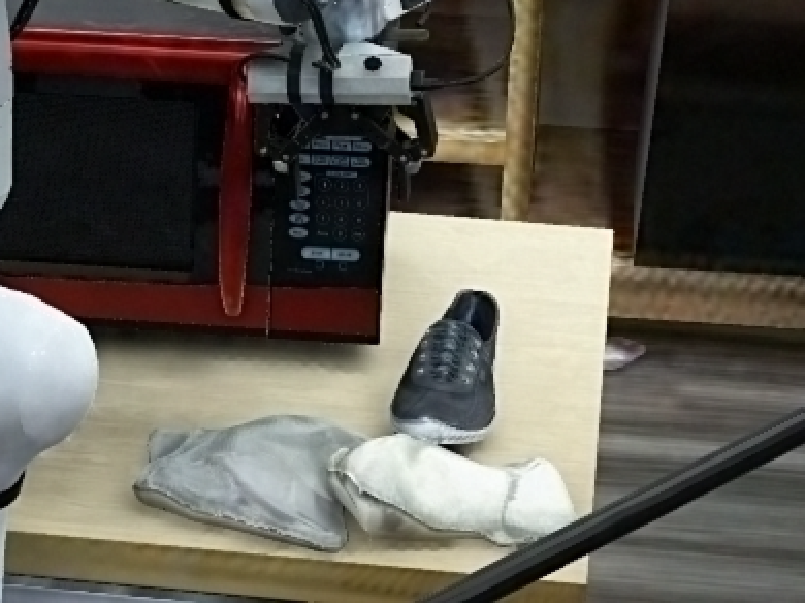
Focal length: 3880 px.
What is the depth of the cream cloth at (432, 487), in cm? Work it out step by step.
Real size ≈ 20.1 cm
Edge pixels: (330, 483), (567, 494)
Size in pixels = sqrt((567 - 330)^2 + (494 - 483)^2) = 237 px
Distance from the camera = focal length * real size / size in pixels = 3880 * 20.1 / 237 = 329.1 cm
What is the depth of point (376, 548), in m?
3.095
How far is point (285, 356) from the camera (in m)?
3.474
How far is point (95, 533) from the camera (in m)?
3.101
